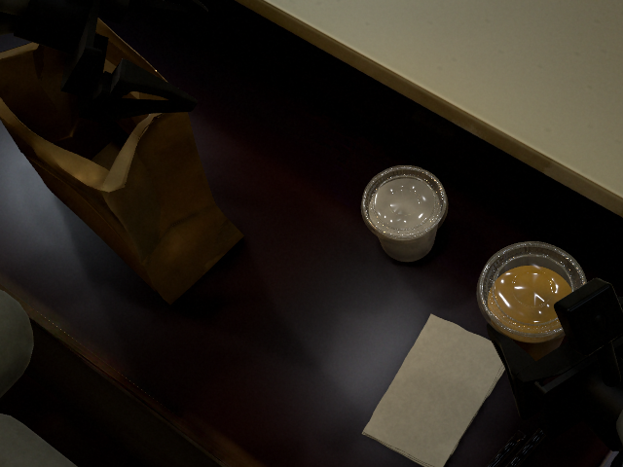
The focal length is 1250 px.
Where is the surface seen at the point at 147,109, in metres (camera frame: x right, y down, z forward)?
(-0.130, -0.098, 0.988)

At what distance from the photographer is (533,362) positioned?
0.960 meters

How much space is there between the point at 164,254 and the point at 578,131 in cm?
43.2

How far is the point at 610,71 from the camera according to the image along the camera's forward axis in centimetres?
113.5

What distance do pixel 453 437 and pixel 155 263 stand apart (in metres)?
0.344

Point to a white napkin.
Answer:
(446, 410)

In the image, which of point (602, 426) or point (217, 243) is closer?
point (602, 426)

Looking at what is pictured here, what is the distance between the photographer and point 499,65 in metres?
1.152

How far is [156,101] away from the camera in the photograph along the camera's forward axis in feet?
3.254

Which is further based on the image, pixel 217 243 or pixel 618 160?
pixel 217 243

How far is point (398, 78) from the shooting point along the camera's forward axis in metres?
1.166

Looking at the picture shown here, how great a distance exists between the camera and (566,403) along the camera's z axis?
964 millimetres

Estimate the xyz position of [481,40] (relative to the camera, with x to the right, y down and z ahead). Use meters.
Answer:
(0.159, -0.181, 1.168)

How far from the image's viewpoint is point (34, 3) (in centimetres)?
94.0

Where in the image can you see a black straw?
(536,440)

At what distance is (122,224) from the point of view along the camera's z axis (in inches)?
45.86

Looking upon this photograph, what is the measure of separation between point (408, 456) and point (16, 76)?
1.758ft

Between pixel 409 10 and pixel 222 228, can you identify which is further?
pixel 222 228

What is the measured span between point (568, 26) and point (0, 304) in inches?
23.33
